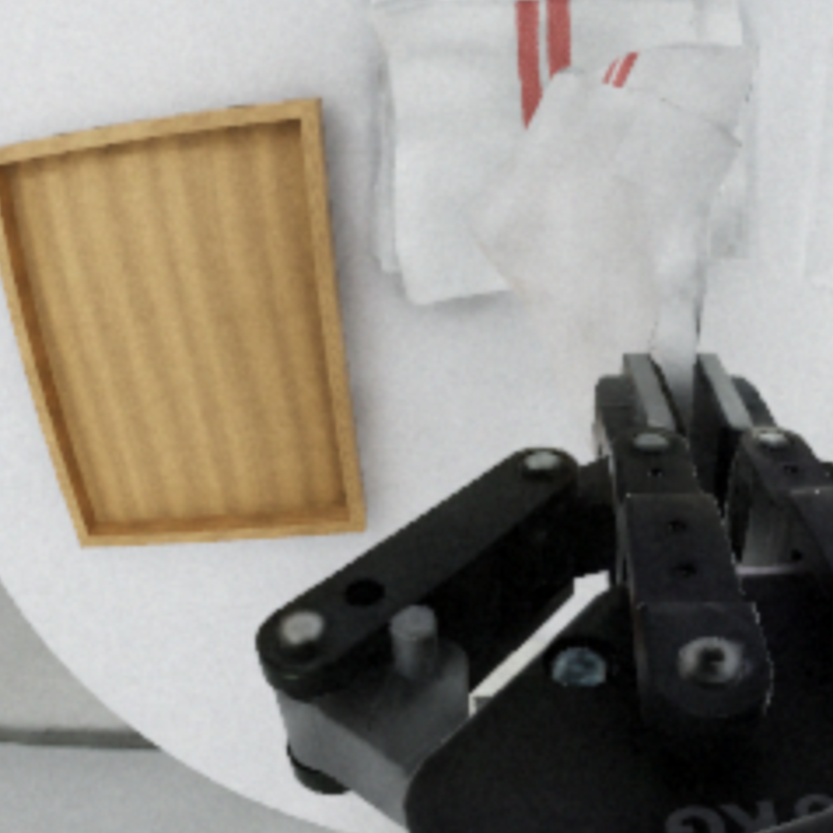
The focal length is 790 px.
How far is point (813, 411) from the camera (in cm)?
47.6
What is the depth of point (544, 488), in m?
0.114
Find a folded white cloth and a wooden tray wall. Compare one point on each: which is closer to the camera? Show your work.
Folded white cloth: at (631, 148), depth ≈ 18.6 cm
Wooden tray wall: at (131, 127), depth ≈ 33.2 cm
Depths: 18.6 < 33.2
Closer: folded white cloth
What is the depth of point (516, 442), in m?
0.461
